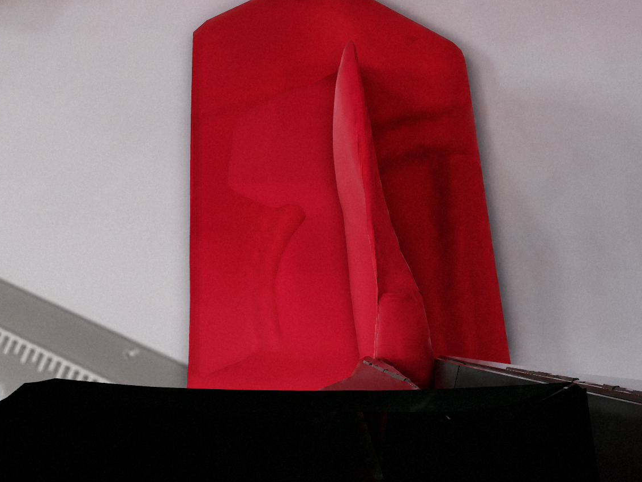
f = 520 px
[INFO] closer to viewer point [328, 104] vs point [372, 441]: point [372, 441]
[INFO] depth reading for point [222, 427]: 29 millimetres
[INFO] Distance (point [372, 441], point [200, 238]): 73 millimetres
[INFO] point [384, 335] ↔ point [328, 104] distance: 74 millimetres
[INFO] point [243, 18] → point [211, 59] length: 15 millimetres
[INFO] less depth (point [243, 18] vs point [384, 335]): point [384, 335]
